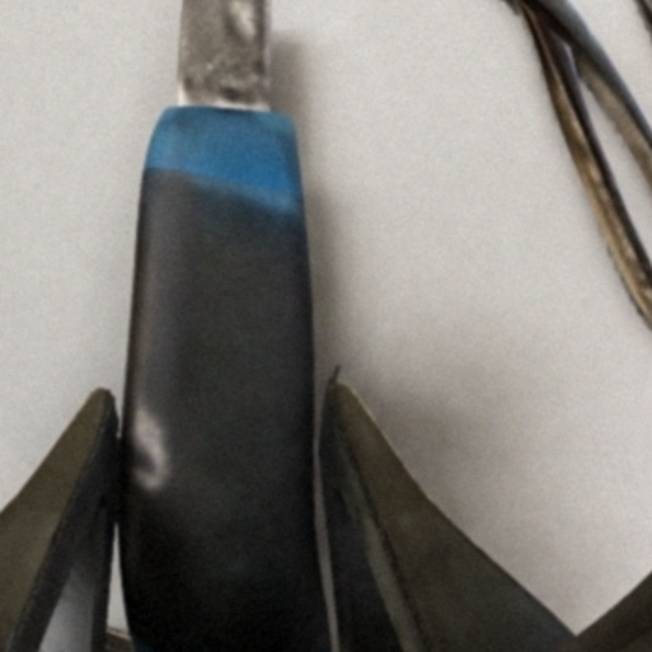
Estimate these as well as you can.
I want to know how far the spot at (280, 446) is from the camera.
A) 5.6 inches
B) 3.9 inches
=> B
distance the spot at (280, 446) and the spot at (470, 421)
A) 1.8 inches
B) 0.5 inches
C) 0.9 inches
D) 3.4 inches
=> D
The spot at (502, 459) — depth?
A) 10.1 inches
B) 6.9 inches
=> B
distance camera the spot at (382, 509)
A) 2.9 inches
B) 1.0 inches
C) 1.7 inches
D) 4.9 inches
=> A
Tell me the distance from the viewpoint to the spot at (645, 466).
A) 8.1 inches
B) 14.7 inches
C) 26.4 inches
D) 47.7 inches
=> A
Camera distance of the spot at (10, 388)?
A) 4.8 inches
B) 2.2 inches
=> A
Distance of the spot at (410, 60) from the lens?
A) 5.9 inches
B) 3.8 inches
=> A
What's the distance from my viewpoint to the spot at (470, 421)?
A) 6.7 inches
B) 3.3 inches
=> A
